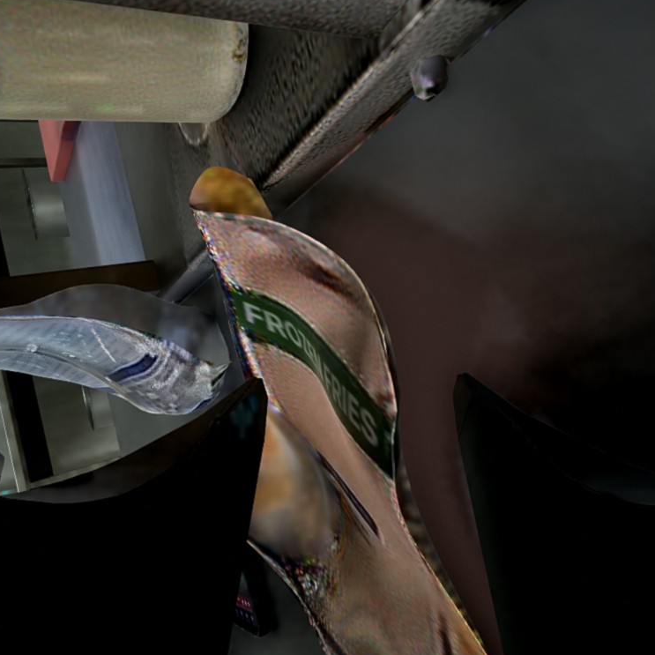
- distance between the red cutting board @ (56, 157) and the point at (285, 487): 71.9cm
- the red cutting board @ (56, 157) depth value: 76.7cm
- front-most of the point at (632, 26), the point at (363, 268): the point at (632, 26)
- the point at (230, 147) z-depth: 24.1cm
- distance from camera to the point at (220, 254): 20.7cm
- estimated depth of the point at (285, 487): 26.0cm
- the point at (267, 321) depth (from camera): 21.0cm
- 3D dist the point at (632, 26) to the point at (192, 529): 13.1cm
